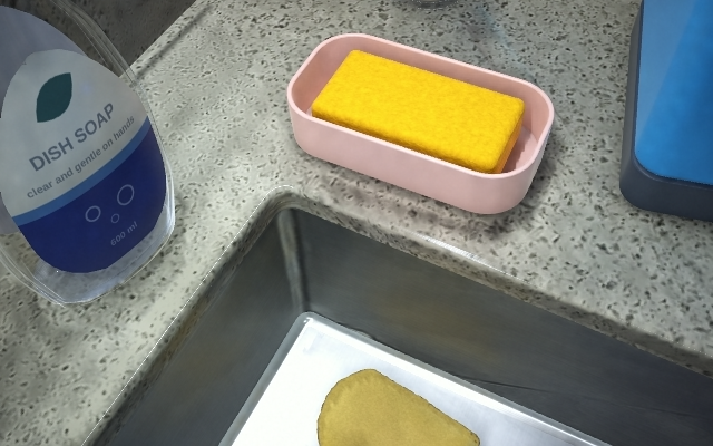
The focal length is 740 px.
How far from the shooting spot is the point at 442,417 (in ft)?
1.574

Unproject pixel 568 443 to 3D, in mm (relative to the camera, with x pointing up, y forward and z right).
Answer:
(-144, 487, 139)

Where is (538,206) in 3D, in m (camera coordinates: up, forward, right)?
(0.009, 0.408, 0.100)

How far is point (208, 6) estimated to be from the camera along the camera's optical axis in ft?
1.717

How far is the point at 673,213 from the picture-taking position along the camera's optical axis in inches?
15.63

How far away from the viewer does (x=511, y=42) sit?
0.490m

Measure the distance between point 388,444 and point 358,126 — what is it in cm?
20.5

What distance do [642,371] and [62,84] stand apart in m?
0.319

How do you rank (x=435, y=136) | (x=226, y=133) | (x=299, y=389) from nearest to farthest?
(x=435, y=136) → (x=226, y=133) → (x=299, y=389)

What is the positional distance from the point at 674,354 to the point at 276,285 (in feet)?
0.783

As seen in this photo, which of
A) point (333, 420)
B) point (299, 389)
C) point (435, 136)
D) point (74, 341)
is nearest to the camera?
point (74, 341)

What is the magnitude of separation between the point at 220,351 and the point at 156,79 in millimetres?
181

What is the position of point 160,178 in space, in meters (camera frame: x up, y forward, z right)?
(0.022, 0.363, -0.096)

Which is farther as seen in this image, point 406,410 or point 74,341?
point 406,410

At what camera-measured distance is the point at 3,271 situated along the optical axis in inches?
15.49

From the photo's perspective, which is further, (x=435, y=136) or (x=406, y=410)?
(x=406, y=410)

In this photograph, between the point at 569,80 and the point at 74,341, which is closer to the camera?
the point at 74,341

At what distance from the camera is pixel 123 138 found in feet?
1.063

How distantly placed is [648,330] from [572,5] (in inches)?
9.92

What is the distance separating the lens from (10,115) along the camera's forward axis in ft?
0.912

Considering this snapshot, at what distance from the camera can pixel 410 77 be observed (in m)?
0.426

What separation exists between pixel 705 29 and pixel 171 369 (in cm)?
29.9

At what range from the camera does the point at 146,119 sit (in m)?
0.338
